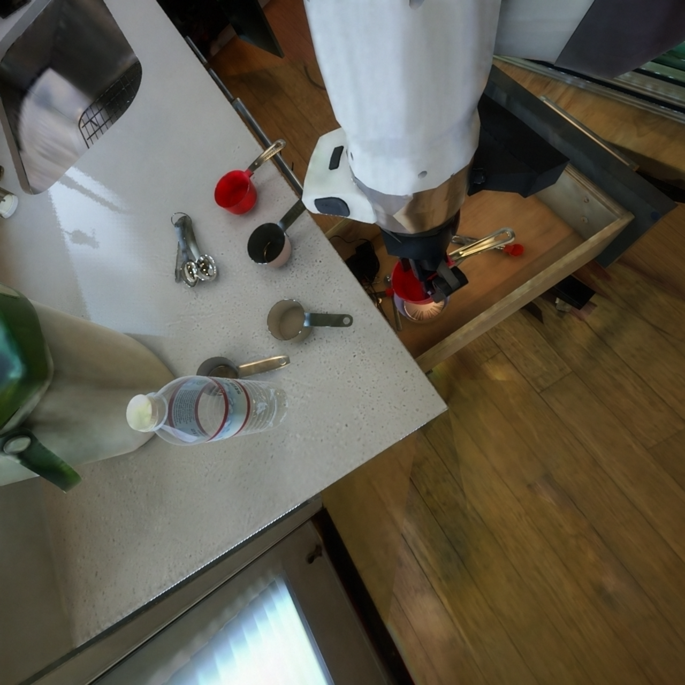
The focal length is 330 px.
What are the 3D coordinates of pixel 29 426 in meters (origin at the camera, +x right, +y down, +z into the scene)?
(-0.298, 0.080, 0.310)

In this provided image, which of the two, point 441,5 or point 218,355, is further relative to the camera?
point 218,355

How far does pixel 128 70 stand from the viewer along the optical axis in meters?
1.104

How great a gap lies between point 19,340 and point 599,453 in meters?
1.394

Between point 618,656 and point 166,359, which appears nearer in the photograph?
point 166,359

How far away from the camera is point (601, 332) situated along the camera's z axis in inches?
43.60

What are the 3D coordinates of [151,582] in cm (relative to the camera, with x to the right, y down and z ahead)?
(-26.1, 32.8, 44.5)

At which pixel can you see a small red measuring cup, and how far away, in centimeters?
(235, 193), 52.6 centimeters

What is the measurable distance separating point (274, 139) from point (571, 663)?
2.438 metres

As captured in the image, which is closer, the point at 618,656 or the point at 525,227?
the point at 525,227

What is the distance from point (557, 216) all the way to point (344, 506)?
1182 millimetres

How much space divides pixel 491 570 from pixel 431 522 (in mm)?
226

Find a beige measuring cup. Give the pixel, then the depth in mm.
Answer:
(284,322), 453 mm

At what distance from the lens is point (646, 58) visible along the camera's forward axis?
166mm

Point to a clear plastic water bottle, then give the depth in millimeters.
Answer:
(217, 402), 287 millimeters

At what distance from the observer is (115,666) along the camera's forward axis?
1.804 feet

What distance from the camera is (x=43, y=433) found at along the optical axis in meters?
0.326

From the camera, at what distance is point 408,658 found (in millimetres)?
1111

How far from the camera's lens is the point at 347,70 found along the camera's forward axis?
0.482 ft

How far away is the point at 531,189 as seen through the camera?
0.812 feet

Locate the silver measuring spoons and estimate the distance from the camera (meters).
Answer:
[187,232], 0.535 meters

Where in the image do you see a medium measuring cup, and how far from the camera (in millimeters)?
(263, 241), 480 millimeters

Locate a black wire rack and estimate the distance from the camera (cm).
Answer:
[120, 108], 107.3 cm
